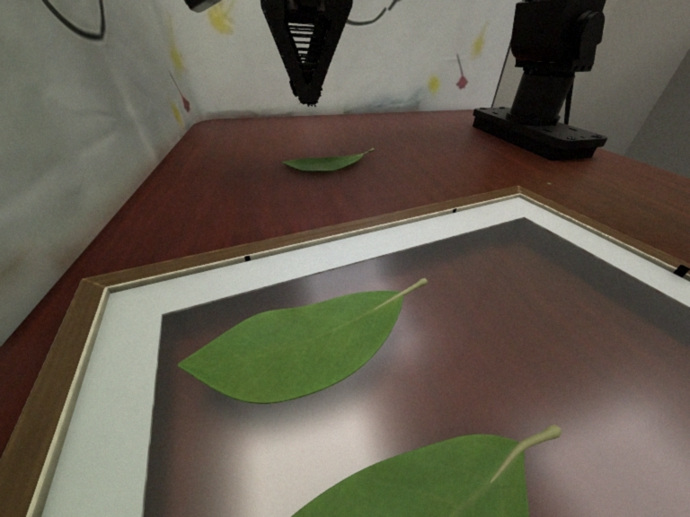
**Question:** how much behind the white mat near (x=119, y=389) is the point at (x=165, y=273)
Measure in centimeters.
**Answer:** 4.7

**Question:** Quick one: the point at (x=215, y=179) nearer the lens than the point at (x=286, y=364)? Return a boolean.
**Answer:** false

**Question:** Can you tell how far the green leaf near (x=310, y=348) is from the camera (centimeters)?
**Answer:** 11.7

